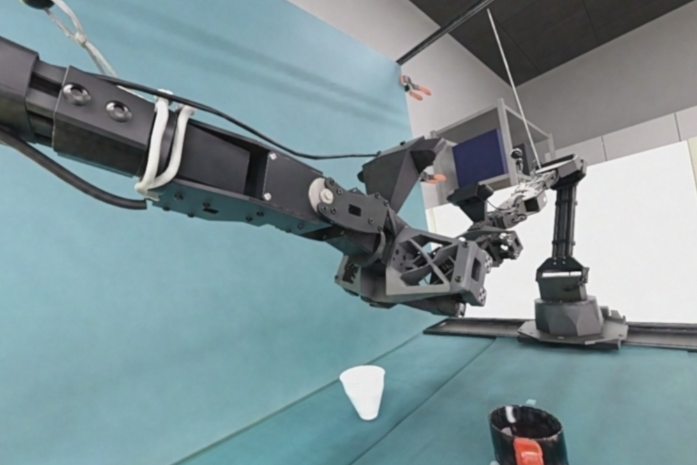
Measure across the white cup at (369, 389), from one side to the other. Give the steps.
Physical size ~ 6.5 cm
Edge pixels: (350, 399), (383, 382)
Apparent size = sqrt((383 - 350)**2 + (399 - 382)**2) = 37 px
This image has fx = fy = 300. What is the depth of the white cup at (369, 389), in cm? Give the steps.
Depth = focal length * physical size / apparent size = 300 * 6.5 / 37 = 52.7 cm
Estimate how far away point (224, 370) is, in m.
0.571
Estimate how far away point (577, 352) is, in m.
0.660
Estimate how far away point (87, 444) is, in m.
0.429
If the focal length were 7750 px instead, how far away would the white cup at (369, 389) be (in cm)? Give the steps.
Depth = focal length * physical size / apparent size = 7750 * 6.5 / 37 = 1361.5 cm
